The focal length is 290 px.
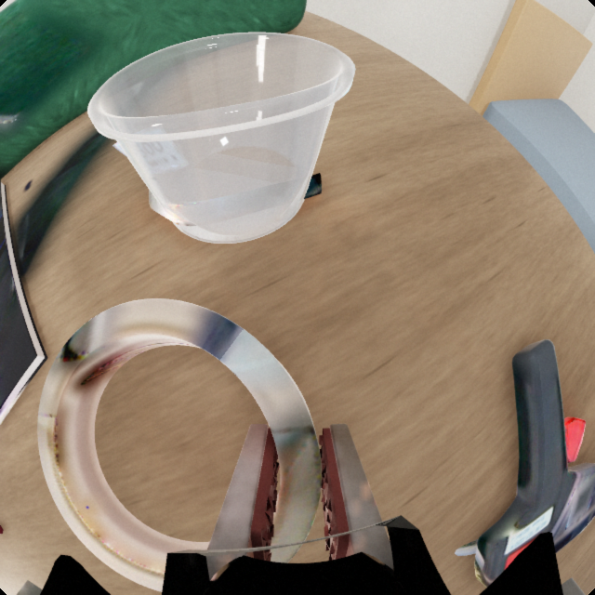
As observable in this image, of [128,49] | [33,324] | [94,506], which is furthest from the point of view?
[128,49]

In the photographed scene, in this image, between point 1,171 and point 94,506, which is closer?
point 94,506

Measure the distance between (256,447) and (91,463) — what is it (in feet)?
0.249

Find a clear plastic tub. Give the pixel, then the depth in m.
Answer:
(214, 142), 0.075 m

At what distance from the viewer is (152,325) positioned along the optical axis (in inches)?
3.04

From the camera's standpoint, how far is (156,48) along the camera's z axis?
179 millimetres

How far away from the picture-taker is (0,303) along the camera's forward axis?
0.400 ft

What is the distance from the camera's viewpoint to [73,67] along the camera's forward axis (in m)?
0.143

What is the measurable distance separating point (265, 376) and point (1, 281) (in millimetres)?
215

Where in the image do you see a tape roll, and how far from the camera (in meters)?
(270, 382), 0.073 meters

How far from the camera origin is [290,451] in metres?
0.067

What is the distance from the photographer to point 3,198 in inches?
6.34

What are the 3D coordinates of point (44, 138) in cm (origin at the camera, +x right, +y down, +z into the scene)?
(-26.7, -16.8, 18.4)

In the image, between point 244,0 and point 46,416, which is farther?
point 244,0

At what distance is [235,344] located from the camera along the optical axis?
76 mm

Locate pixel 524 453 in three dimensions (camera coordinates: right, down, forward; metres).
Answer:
(0.119, 0.081, 0.100)

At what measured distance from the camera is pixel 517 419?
112 mm

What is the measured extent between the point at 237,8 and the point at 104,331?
1.037 feet

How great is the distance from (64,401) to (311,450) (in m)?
0.084
